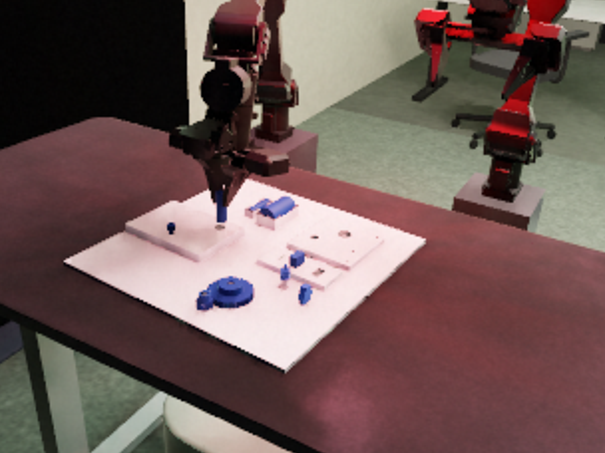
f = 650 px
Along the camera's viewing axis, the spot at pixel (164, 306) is 84.8 centimetres out.
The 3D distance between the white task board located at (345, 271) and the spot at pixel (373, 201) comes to 25.3 centimetres.
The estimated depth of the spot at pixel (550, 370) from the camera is 77.5 centimetres.
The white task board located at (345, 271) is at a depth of 94.0 centimetres.
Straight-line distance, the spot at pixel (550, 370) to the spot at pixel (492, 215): 44.2 centimetres.
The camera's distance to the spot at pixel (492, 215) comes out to 117.0 centimetres.
